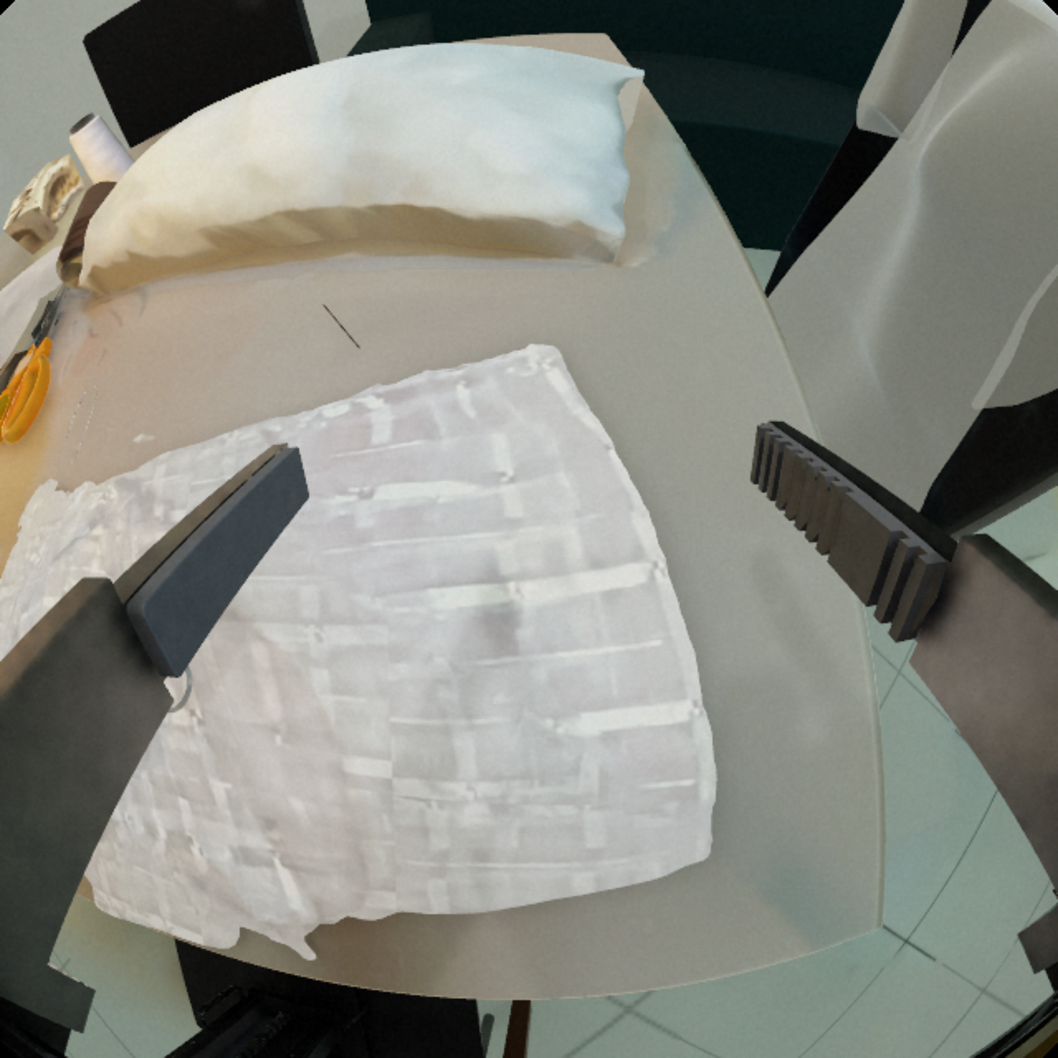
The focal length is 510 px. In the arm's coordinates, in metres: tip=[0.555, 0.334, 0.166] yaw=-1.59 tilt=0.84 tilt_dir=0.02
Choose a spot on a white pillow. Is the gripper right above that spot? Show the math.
White pillow: at (460, 119)
Where the gripper would land: (542, 573)
Error right in the image ≈ -0.024 m
Error up in the image ≈ 0.201 m
Image right, in the arm's axes = (cos(yaw), sin(yaw)) = (cos(-1.59), sin(-1.59)) = (-0.019, -1.000)
Image up, in the arm's axes = (-sin(yaw), cos(yaw)) = (1.000, -0.019)
Move = error right × image right + error up × image up = -0.024 × (-0.019, -1.000) + 0.201 × (1.000, -0.019) = (0.201, 0.020) m
Goal = tip + move = (0.555, 0.334) + (0.201, 0.020) = (0.756, 0.354) m
Length of the move = √(0.201² + 0.020²) = 0.202 m
Lined up (within 0.02 m)? 0.202 ≥ 0.02, so no
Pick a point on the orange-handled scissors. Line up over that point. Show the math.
Orange-handled scissors: at (27, 404)
Where the gripper would land: (542, 573)
Error right in the image ≈ -0.359 m
Error up in the image ≈ 0.133 m
Image right, in the arm's axes = (cos(yaw), sin(yaw)) = (cos(-1.59), sin(-1.59)) = (-0.019, -1.000)
Image up, in the arm's axes = (-sin(yaw), cos(yaw)) = (1.000, -0.019)
Move = error right × image right + error up × image up = -0.359 × (-0.019, -1.000) + 0.133 × (1.000, -0.019) = (0.140, 0.356) m
Goal = tip + move = (0.555, 0.334) + (0.140, 0.356) = (0.695, 0.690) m
Length of the move = √(0.140² + 0.356²) = 0.383 m
Lined up already (within 0.02 m)? 0.383 ≥ 0.02, so no
